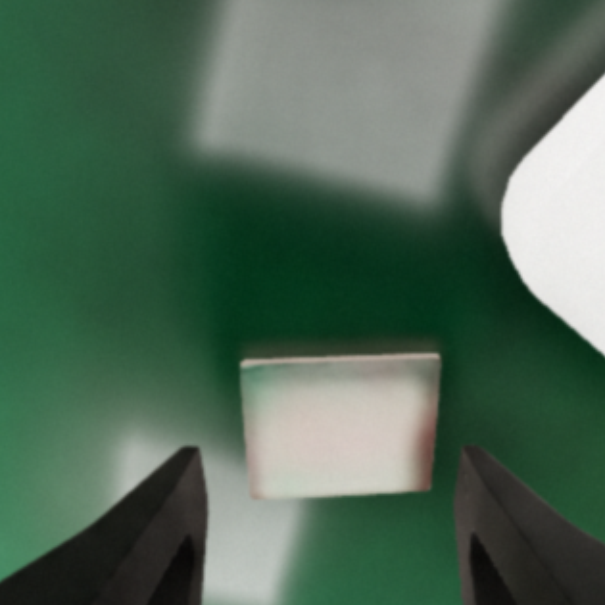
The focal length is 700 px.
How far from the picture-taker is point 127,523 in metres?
0.081

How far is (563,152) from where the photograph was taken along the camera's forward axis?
0.088m

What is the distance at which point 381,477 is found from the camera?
132 mm

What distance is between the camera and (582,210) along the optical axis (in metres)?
0.084

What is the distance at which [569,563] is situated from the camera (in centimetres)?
6.7

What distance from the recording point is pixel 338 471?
0.131m

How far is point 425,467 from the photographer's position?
13.0cm

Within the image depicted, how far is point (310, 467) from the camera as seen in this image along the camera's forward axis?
0.431ft
